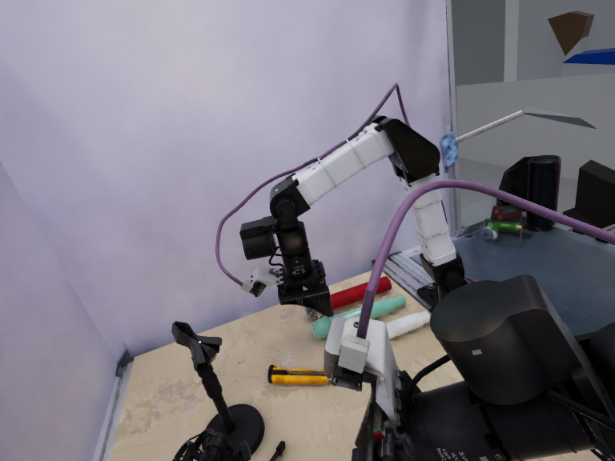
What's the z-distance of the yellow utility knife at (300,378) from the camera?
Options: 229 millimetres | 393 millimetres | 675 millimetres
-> 675 millimetres
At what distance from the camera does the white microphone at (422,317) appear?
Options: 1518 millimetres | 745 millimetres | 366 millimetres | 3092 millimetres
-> 745 millimetres
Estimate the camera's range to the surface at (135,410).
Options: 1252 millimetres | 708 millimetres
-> 708 millimetres
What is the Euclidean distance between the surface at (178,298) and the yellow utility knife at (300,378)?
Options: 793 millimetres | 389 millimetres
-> 389 millimetres
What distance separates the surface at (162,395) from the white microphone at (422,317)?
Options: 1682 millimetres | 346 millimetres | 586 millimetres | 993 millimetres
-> 586 millimetres
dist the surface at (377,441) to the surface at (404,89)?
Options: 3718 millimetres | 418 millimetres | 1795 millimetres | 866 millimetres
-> 866 millimetres
